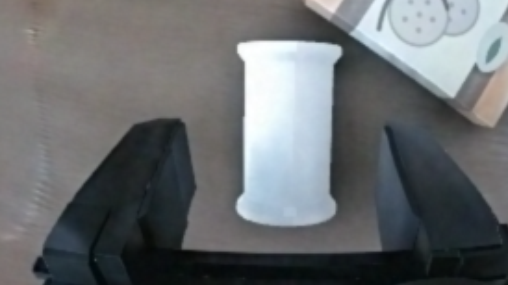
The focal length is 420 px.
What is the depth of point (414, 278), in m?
0.070
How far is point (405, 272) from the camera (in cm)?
7.5
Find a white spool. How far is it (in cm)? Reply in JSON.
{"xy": [292, 182], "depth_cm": 10.9}
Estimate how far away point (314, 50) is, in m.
0.107
